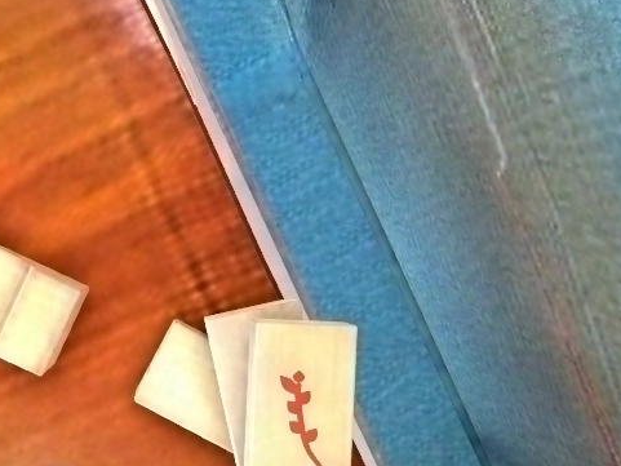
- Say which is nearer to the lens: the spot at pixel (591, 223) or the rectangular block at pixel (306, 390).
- Closer: the rectangular block at pixel (306, 390)
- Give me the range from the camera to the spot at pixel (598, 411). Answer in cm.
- About 38.3 centimetres.
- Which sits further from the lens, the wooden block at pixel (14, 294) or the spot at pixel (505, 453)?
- I'd go with the spot at pixel (505, 453).
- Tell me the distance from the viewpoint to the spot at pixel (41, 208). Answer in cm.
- Looks like 23.3 centimetres.
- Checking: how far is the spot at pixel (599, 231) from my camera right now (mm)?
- About 340 millimetres from the camera.
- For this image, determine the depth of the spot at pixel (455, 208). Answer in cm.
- 43.1 centimetres from the camera.
